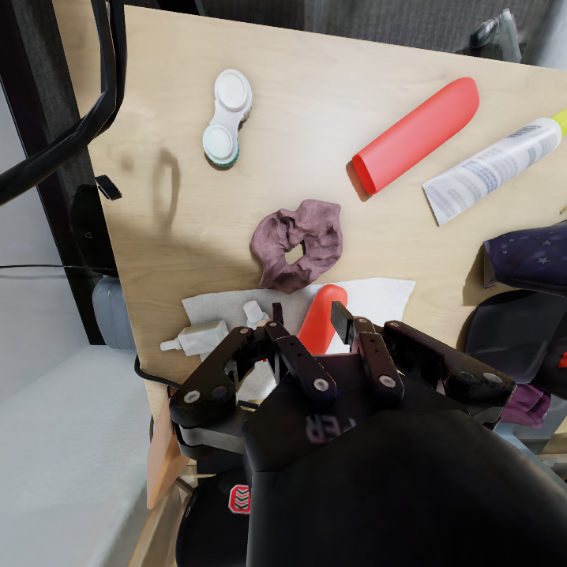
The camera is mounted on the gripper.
how far is point (321, 159) from the red case at (436, 118) in real life around 3.9 in
Which has more distance from the camera: the white tube at (536, 144) or point (144, 396)? point (144, 396)
camera to the red case at (436, 118) distance pls around 6.5 in
How far is it from the purple scrunchie at (294, 226) over to the white tube at (536, 144)? around 8.8 in
Estimate the true distance between point (144, 396) and point (156, 85). around 35.9 in
Tell which is farther away: point (70, 339) or the purple scrunchie at (294, 226). point (70, 339)
Give the range difference of point (16, 270) relative to point (138, 15). around 21.2 in
